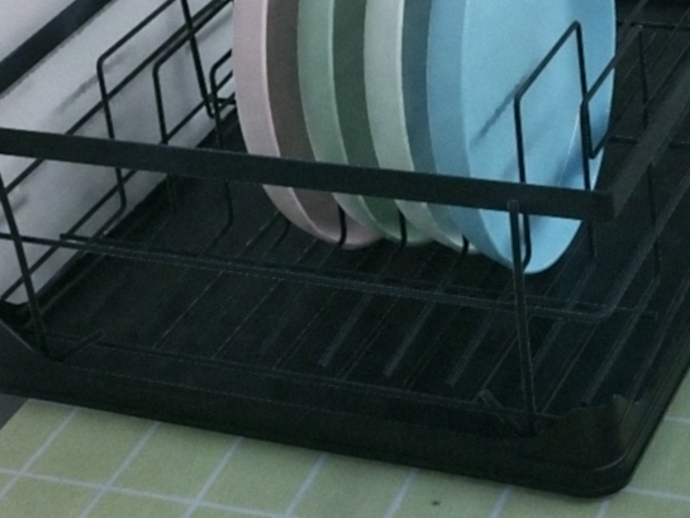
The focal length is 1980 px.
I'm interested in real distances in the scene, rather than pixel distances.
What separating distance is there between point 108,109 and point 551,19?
0.667 feet

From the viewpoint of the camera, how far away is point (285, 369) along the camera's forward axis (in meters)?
0.831

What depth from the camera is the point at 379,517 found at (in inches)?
29.88

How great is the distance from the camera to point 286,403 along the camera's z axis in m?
0.810

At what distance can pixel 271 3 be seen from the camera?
2.752 ft

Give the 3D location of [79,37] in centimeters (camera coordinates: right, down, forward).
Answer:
(-12.2, -10.2, 91.9)

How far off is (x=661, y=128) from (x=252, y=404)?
20.0 cm

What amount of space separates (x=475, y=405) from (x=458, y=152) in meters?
0.099

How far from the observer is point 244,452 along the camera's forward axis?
80.4 centimetres

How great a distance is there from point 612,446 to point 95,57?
13.09 inches

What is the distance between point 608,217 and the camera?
0.694 meters

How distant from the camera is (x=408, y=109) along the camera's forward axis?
83.1 cm

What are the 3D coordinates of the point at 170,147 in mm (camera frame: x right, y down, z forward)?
(-67, -43, 762)

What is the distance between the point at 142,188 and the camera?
3.240ft

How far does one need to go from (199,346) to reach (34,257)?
0.129 metres

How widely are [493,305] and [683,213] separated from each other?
0.634 ft

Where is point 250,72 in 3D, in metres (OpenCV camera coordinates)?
(-0.038, -0.075, 0.804)

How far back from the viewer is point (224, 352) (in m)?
0.847
